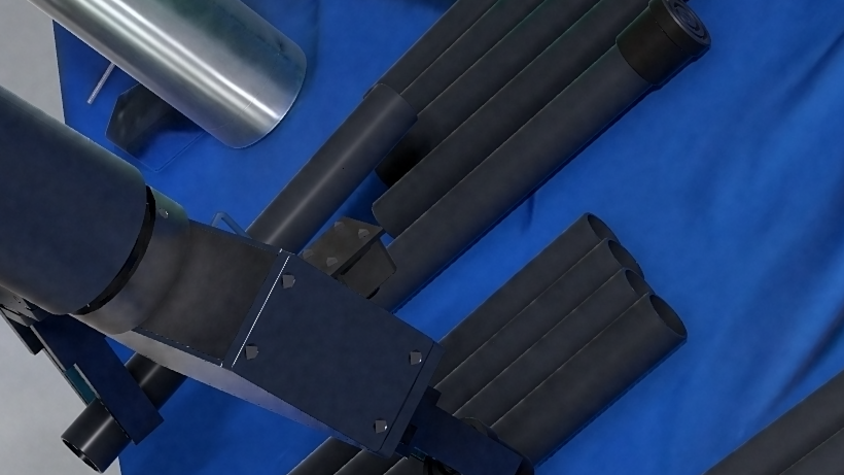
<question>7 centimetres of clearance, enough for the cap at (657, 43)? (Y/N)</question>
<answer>Y</answer>
